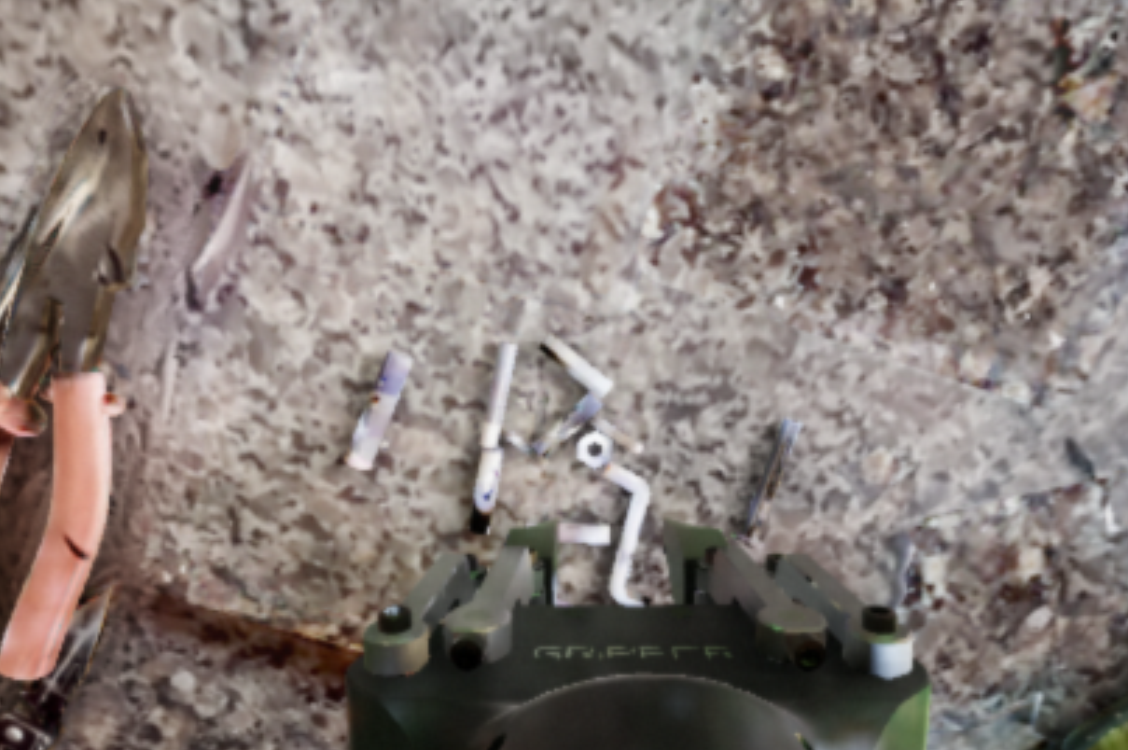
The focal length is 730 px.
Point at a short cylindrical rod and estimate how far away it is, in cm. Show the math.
Position in the image: (370, 415)
Edge pixels: (355, 466), (401, 353)
Span in pixels = sqrt((401 - 355)^2 + (466 - 353)^2) = 122 px
Real span ≈ 4.5 cm
Distance = focal length * real span / span in pixels = 730 * 4.5 / 122 = 26.9 cm
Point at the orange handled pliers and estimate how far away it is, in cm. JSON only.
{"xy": [85, 275], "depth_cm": 25.4}
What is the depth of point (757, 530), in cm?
27.2
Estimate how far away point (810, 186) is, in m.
0.262
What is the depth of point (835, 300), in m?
0.268
